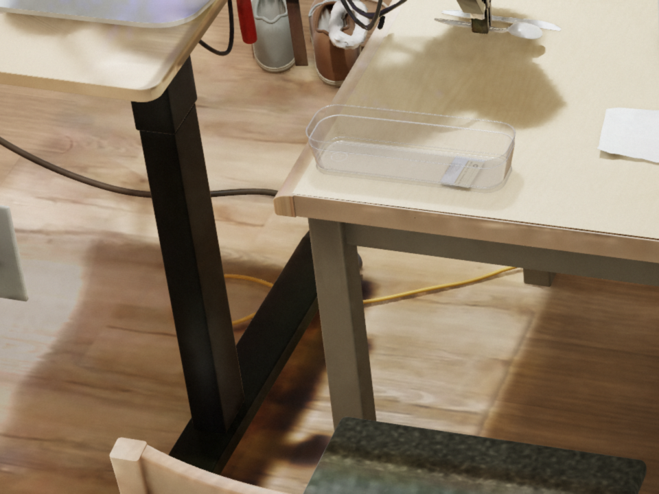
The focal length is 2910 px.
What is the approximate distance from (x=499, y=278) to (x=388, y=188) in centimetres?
110.5

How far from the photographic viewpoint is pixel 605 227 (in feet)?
11.10

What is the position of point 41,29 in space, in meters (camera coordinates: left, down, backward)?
(0.373, -0.282, -3.769)

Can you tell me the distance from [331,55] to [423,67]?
133.1 centimetres

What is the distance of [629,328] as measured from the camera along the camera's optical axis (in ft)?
14.56

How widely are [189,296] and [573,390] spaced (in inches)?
25.32

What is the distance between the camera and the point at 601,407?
4.30 metres

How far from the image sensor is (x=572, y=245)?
3.40 m

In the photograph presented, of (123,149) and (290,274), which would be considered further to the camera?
(123,149)

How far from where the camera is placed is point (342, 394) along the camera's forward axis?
12.175 ft

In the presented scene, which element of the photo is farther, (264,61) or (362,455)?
(264,61)

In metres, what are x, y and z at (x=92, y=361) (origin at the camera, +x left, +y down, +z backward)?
(0.367, 0.177, -4.505)

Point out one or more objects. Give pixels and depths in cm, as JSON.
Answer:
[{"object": "white plastic spoon", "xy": [529, 31], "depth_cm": 367.6}, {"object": "clear plastic container", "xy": [344, 154], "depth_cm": 348.8}, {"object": "white napkin", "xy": [656, 132], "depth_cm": 352.0}]

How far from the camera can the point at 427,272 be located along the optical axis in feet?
15.10

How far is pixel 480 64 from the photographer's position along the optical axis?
3.68 meters

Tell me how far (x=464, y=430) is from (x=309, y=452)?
229 mm

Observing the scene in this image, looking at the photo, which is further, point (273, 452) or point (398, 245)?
point (273, 452)

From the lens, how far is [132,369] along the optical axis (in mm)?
4479
